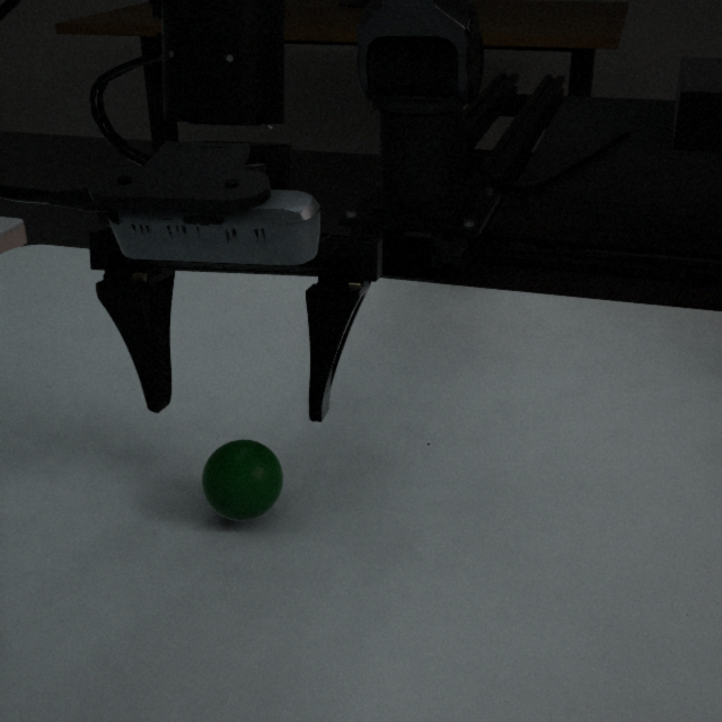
Please give distance of the wire at pixel [546, 182] from the green ball at pixel [229, 474]. Answer: around 25.0 in
Please give distance of the spot at pixel [183, 440] from the spot at pixel [35, 686]. Answer: around 7.9 in
Please give distance of the spot at pixel [194, 492] from the spot at pixel [218, 188]. Answer: around 8.3 in
Please give distance of the spot at pixel [714, 483] from the spot at pixel [1, 598]. Answer: around 15.0 in
Given the spot at pixel [1, 598] and the spot at pixel [183, 440], return the one closer to the camera. Answer: the spot at pixel [1, 598]
How far does the wire at pixel [546, 182] lie from the point of view of this shot? Answer: around 39.5 in
Need depth of the spot at pixel [194, 492] from the camera. Answer: around 20.8 in
